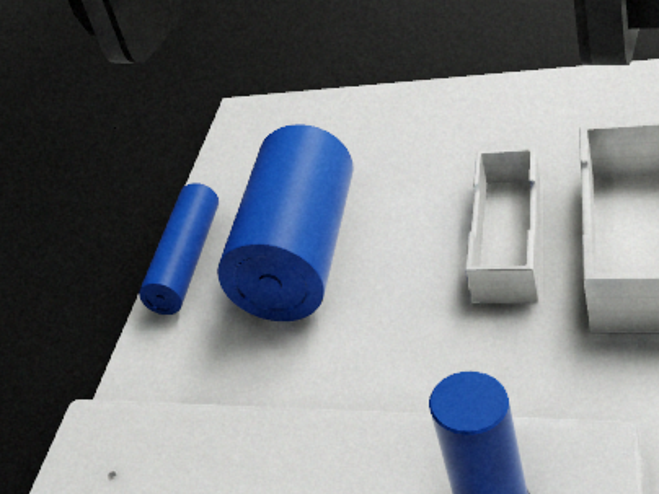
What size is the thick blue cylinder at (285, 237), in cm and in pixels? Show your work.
True size ≈ 6.5 cm
Endpoints: (259, 317), (322, 129)
Size in pixels = √((322 - 259)² + (317 - 129)²) = 198 px
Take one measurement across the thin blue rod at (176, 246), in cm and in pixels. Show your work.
True size ≈ 1.5 cm
Endpoints: (160, 240), (200, 256)
Size in pixels = √((200 - 160)² + (256 - 240)²) = 43 px
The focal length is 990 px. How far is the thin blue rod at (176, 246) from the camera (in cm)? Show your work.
Depth = focal length × true size / size in pixels = 990 × 1.5 / 43 = 34.5 cm
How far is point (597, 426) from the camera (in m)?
0.230
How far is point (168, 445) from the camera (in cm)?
26.3
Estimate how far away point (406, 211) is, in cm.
33.0
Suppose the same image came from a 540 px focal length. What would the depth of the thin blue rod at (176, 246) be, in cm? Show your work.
Depth = focal length × true size / size in pixels = 540 × 1.5 / 43 = 18.8 cm
